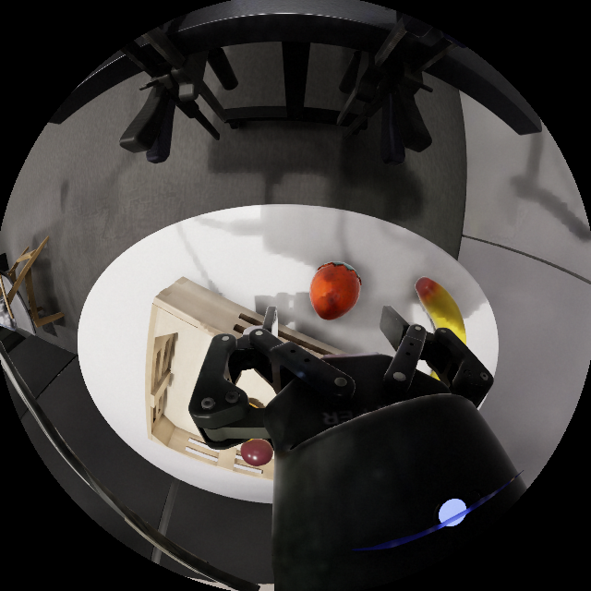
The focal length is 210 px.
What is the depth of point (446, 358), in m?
0.108
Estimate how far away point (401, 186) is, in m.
0.803
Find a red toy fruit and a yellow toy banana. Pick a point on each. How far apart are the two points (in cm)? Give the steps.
Red toy fruit: pixel (337, 278), depth: about 15.6 cm
Yellow toy banana: pixel (433, 304), depth: about 17.3 cm
Difference across the image: about 10.6 cm
Depth difference = 17.3 - 15.6 = 1.7 cm
Straight-line distance = sqrt(difference across the image^2 + depth difference^2) = sqrt(10.6^2 + 1.7^2) = 10.7 cm
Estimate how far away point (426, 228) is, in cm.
87.9
